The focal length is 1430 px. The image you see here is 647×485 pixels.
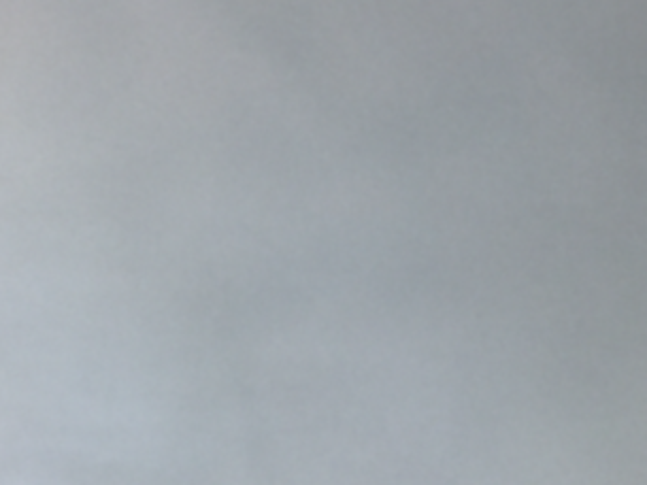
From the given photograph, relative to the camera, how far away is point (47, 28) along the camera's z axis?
0.889 feet

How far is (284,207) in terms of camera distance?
0.270 metres

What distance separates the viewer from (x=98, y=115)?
0.883 feet

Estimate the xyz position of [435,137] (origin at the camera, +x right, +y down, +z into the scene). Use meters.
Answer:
(0.022, -0.020, 0.276)

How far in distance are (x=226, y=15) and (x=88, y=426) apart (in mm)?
82

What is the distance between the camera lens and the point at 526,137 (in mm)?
278

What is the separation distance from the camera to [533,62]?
281mm

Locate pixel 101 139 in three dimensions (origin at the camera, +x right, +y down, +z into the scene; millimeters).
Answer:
(-41, -19, 269)

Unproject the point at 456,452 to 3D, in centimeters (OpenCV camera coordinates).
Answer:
(2.5, 3.9, 26.6)

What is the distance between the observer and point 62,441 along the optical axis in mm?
258

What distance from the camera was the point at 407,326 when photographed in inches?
10.60

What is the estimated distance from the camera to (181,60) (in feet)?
0.895

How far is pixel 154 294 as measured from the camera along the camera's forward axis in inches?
10.42
